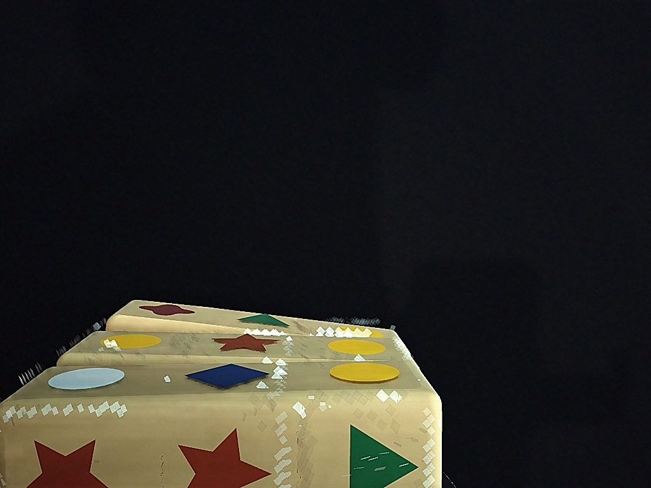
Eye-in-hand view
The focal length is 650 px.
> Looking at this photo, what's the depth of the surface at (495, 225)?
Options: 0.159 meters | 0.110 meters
0.159 meters
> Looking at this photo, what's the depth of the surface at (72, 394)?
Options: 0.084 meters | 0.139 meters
0.084 meters
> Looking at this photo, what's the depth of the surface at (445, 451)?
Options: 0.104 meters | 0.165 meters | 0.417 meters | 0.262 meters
0.165 meters
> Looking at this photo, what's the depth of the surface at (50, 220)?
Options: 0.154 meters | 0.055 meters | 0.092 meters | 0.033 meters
0.154 meters
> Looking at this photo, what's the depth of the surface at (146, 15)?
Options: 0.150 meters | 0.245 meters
0.150 meters
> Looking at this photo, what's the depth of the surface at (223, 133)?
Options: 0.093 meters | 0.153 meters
0.153 meters
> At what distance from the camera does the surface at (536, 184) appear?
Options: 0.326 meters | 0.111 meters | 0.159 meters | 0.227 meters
0.159 meters
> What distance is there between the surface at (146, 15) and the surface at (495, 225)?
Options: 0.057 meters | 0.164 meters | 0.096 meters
0.096 meters
